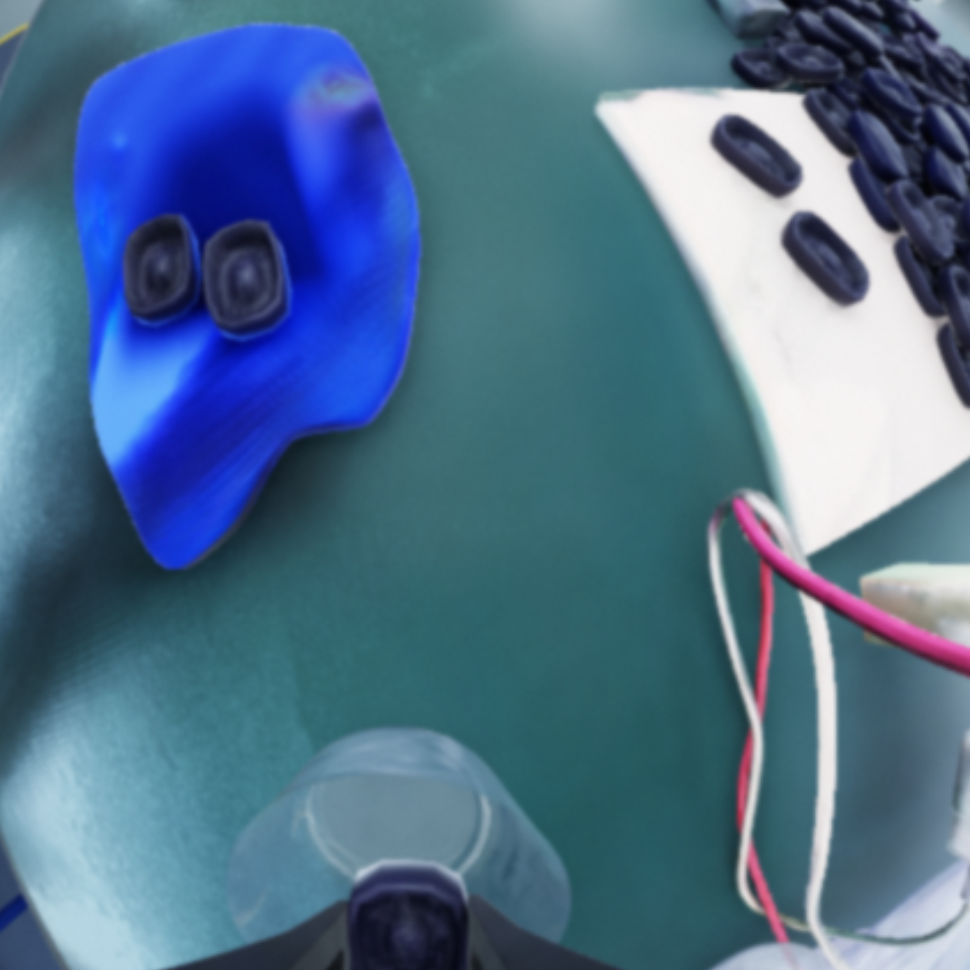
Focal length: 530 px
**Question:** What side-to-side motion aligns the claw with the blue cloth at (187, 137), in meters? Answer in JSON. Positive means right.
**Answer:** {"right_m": -0.113}

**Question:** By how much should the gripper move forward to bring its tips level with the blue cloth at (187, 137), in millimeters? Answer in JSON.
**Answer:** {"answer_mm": 58}

